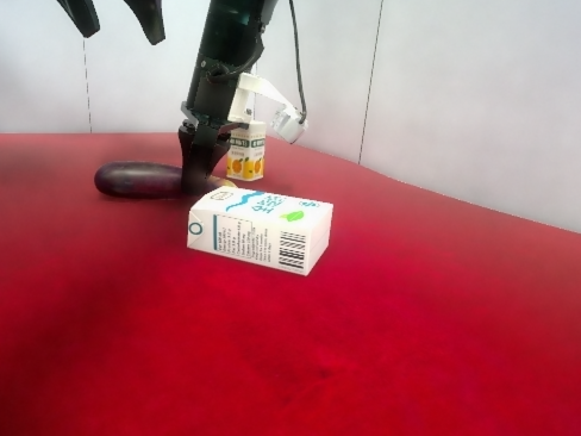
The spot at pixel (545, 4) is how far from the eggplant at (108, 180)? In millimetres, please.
542 mm

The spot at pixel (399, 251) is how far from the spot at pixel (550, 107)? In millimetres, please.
297 mm

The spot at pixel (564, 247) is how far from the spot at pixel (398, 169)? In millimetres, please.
320 mm

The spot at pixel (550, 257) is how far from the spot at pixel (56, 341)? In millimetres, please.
414 mm

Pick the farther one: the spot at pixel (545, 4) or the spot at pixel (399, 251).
the spot at pixel (545, 4)

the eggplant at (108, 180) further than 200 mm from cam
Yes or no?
yes

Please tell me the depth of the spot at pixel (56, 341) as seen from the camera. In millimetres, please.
218 mm

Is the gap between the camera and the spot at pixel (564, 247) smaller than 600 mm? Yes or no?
yes

